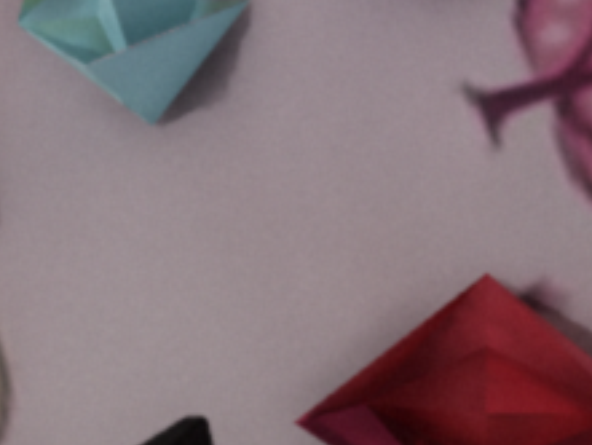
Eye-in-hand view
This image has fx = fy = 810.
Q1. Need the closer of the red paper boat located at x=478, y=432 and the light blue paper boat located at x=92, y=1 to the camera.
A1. red paper boat

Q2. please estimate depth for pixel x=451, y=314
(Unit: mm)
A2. 161

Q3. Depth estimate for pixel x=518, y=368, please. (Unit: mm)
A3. 152

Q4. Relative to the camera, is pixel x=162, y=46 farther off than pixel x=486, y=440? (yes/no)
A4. Yes

